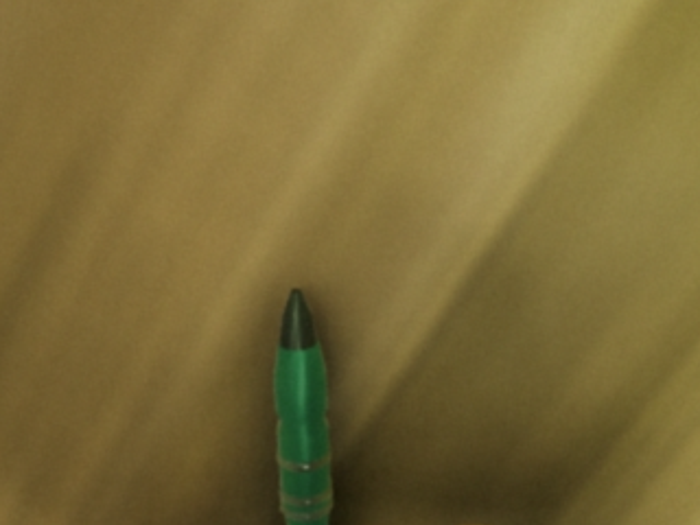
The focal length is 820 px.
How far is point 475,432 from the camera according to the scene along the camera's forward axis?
0.144 metres

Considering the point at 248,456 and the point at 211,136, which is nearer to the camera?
the point at 211,136

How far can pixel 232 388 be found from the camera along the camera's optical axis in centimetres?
14.2

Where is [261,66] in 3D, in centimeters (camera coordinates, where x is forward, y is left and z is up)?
(12.3, 1.3, 2.9)

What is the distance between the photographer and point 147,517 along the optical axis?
15.3 centimetres

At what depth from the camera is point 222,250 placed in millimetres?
133

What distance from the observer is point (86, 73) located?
0.124m

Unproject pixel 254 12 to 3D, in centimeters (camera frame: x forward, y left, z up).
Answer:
(12.0, 1.4, 3.6)

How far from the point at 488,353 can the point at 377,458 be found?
2.8 cm

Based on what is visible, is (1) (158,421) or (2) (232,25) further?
(1) (158,421)

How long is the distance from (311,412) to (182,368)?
24 millimetres

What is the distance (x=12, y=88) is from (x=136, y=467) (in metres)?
0.068

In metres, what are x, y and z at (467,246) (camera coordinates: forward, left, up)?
(0.132, -0.019, 0.003)

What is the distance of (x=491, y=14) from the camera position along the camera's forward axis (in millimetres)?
119

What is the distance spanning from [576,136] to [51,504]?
0.112 m

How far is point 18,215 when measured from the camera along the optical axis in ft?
0.435

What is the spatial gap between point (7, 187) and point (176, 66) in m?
0.033

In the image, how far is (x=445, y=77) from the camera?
0.122 metres

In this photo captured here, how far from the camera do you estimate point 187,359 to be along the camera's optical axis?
0.462ft

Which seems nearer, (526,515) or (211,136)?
(211,136)
